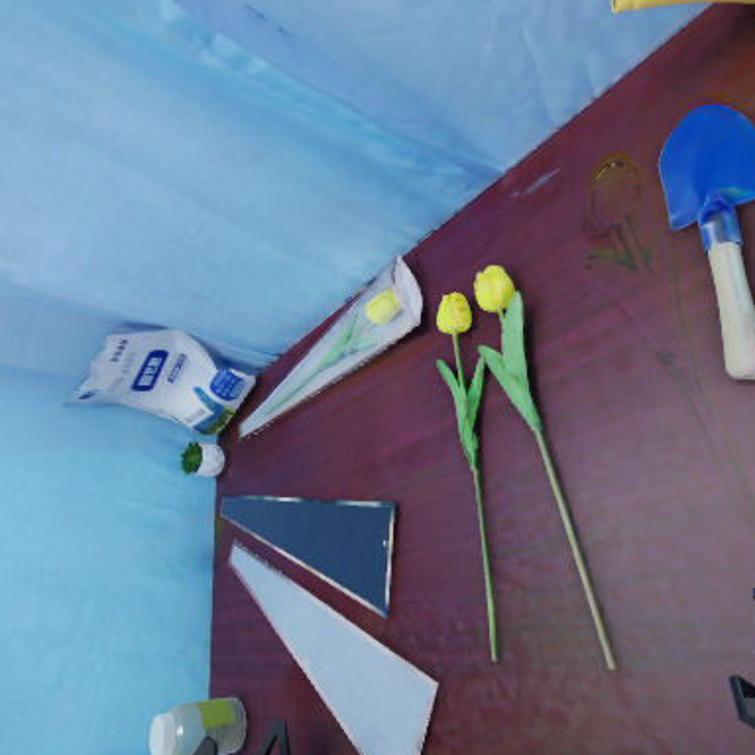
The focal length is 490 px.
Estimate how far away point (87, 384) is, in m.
0.788
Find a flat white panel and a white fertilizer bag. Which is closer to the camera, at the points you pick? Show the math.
Flat white panel: pixel (354, 679), depth ≈ 51.8 cm
White fertilizer bag: pixel (158, 360), depth ≈ 83.4 cm
Comparison: 51.8 < 83.4
Closer to the camera: flat white panel
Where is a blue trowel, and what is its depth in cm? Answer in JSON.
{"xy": [704, 160], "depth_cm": 36.0}
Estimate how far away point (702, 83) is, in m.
0.376
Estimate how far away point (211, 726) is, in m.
0.631
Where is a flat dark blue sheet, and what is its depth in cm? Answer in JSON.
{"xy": [290, 525], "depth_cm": 68.2}
